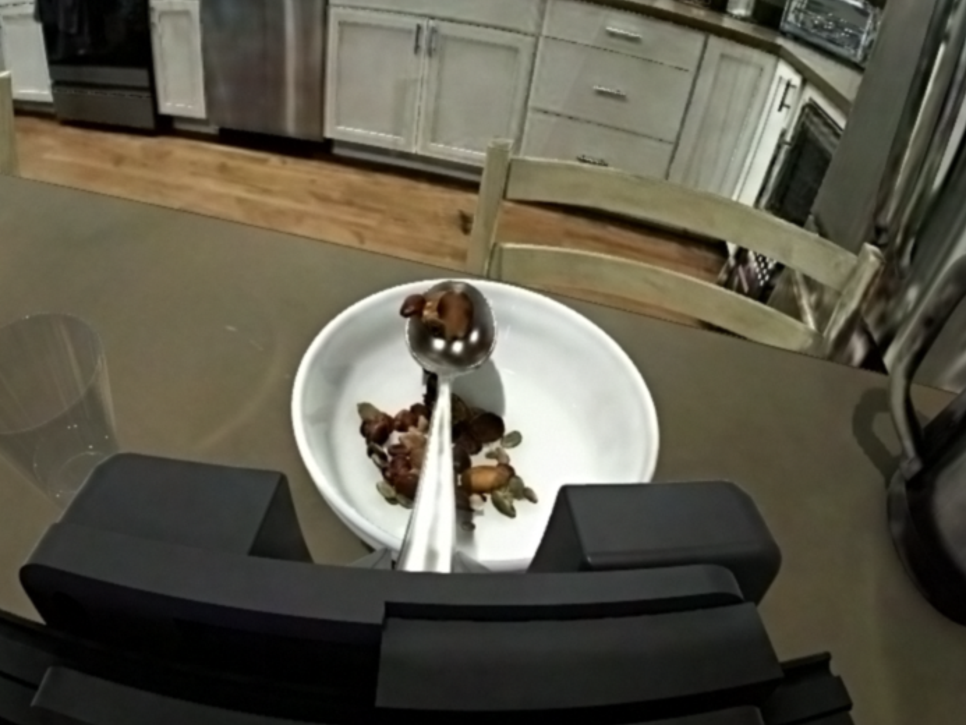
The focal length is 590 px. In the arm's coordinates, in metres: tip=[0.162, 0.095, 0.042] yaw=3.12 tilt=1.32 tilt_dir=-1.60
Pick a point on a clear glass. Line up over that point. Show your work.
Clear glass: at (63, 405)
Spot straight below the gripper: (400, 662)
Error right in the picture ≈ -0.186 m
Error up in the picture ≈ 0.091 m
Picture right, in the arm's axes = (cos(yaw), sin(yaw)) = (cos(3.12), sin(3.12)) = (-1.000, 0.022)
Picture up, in the arm's axes = (-sin(yaw), cos(yaw)) = (-0.022, -1.000)
Move = error right · picture right + error up · picture up = -0.186 · (-1.000, 0.022) + 0.091 · (-0.022, -1.000) = (0.184, -0.095) m
Goal = tip + move = (0.162, 0.095) + (0.184, -0.095) = (0.346, 0.000) m
Length of the move = √(0.184² + (-0.095)²) = 0.207 m
Lined up to begin with (within 0.02 m)? 0.207 ≥ 0.02, so no
